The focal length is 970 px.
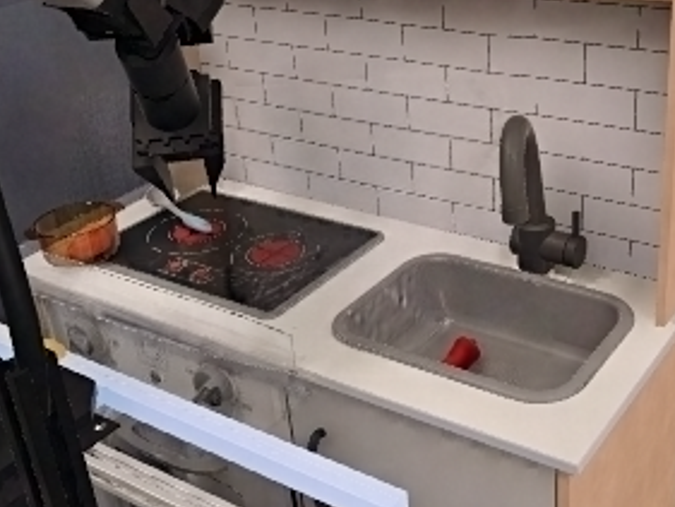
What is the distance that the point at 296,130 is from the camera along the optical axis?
1115mm

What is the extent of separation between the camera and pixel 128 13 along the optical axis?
2.761 ft

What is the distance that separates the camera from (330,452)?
2.879 ft

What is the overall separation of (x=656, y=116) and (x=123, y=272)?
0.553 m

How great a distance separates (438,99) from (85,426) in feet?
1.526

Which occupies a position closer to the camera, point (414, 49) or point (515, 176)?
point (515, 176)

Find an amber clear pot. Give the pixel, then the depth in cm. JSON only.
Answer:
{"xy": [78, 248], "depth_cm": 102.8}

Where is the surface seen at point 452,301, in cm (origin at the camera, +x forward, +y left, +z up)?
(99.4, -11.9, -4.9)

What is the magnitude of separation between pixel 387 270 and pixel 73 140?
0.529 m

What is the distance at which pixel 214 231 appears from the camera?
3.562 feet

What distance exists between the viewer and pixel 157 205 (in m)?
1.145

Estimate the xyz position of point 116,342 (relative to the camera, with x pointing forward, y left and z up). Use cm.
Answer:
(101.8, 22.3, -9.0)

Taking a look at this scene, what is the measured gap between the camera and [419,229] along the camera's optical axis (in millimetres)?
1050

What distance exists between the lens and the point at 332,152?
1095 millimetres

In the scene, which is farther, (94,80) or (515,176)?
(94,80)

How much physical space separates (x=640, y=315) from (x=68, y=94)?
31.06 inches

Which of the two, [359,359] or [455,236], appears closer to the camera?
[359,359]

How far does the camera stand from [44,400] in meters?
0.406
